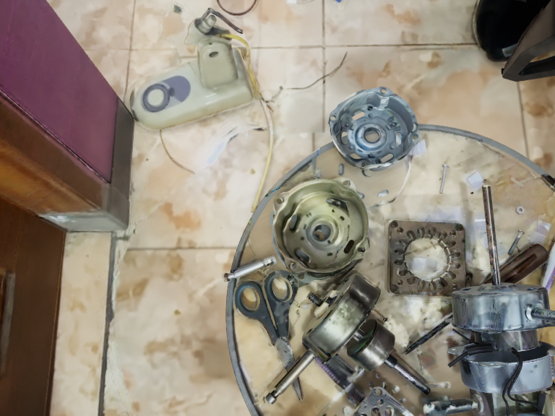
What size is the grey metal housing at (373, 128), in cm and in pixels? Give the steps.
Real span ≈ 9.2 cm
Endpoints: (343, 159), (403, 99)
Apparent span = √((403 − 343)² + (159 − 99)²) = 85 px
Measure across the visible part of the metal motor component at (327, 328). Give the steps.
Real span ≈ 14.2 cm
Endpoints: (268, 402), (367, 281)
Apparent span = √((367 − 268)² + (402 − 281)²) = 156 px
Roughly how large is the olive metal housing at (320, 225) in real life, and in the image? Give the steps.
Real span ≈ 9.0 cm
Endpoints: (273, 230), (368, 221)
Apparent span = √((368 − 273)² + (230 − 221)²) = 95 px
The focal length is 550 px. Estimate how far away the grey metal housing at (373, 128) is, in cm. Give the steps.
Distance from the camera = focal length × real span ÷ apparent span = 550 × 9.2 ÷ 85 = 59.5 cm
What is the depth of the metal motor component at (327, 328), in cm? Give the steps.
Distance from the camera = focal length × real span ÷ apparent span = 550 × 14.2 ÷ 156 = 50.1 cm
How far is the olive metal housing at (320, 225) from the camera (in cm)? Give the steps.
Distance from the camera = focal length × real span ÷ apparent span = 550 × 9.0 ÷ 95 = 52.1 cm
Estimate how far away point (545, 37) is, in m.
0.262
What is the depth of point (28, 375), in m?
0.926
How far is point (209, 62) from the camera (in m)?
1.007
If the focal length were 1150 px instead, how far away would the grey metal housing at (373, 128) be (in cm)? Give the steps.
Distance from the camera = focal length × real span ÷ apparent span = 1150 × 9.2 ÷ 85 = 124.5 cm
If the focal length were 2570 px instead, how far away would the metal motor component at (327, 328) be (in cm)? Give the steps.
Distance from the camera = focal length × real span ÷ apparent span = 2570 × 14.2 ÷ 156 = 233.9 cm
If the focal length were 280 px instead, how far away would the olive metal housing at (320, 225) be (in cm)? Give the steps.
Distance from the camera = focal length × real span ÷ apparent span = 280 × 9.0 ÷ 95 = 26.5 cm
